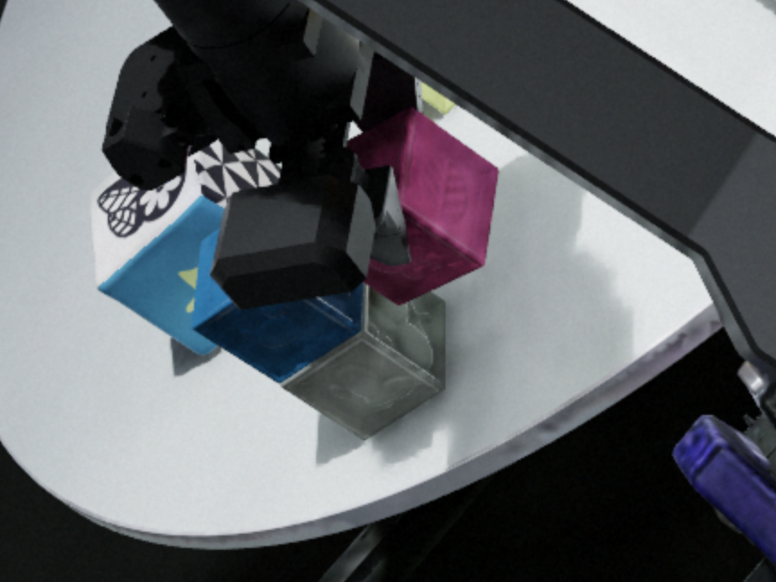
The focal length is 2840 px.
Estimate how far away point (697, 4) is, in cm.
129.8
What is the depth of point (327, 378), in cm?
129.1
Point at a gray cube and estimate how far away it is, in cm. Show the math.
Position in the image: (361, 367)
Endpoints: (333, 421), (438, 296)
Span in the image = √((438 − 333)² + (421 − 296)²) = 163 px
Actual span ≈ 7.7 cm
Depth = focal length × actual span / span in the image = 2840 × 7.7 / 163 = 134.2 cm
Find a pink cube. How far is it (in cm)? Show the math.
Position in the image: (421, 166)
Endpoints: (417, 111), (438, 287)
Span in the image = √((438 − 417)² + (287 − 111)²) = 177 px
Actual span ≈ 7.7 cm
Depth = focal length × actual span / span in the image = 2840 × 7.7 / 177 = 123.5 cm
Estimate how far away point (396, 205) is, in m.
1.171
